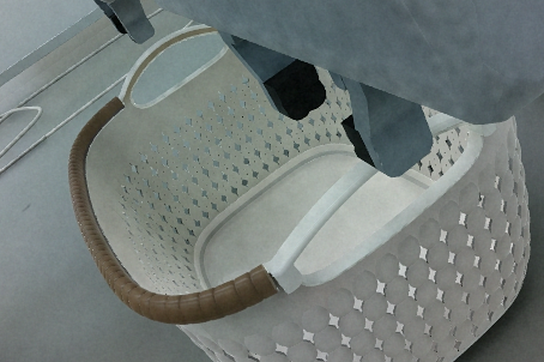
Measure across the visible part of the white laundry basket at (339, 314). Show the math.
Actual span: about 28.4 cm
Edges: (68, 170), (513, 301)
Span in pixels = sqrt((513 - 68)^2 + (301 - 170)^2) = 464 px
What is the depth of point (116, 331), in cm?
46.8
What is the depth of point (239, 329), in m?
0.230
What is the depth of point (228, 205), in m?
0.508
